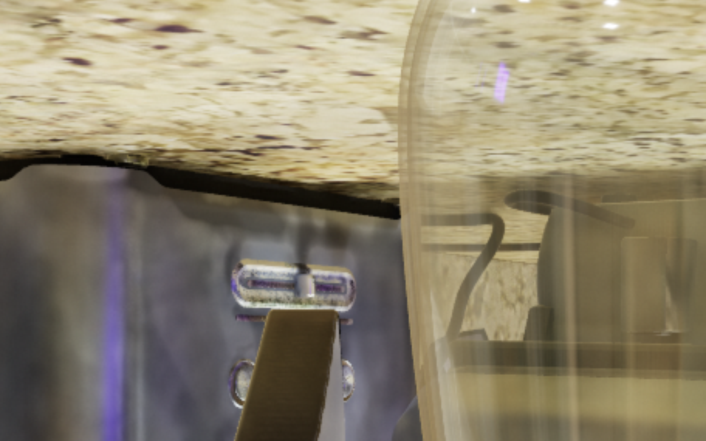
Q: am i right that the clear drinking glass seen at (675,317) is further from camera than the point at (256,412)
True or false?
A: True.
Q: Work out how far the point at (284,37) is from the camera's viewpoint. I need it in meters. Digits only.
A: 0.359
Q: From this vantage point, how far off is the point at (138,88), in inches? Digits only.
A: 17.2
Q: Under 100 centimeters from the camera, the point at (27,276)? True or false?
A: True.
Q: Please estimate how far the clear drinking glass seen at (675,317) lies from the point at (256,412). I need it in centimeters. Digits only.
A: 8.1
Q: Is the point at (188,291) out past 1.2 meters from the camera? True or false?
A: False.
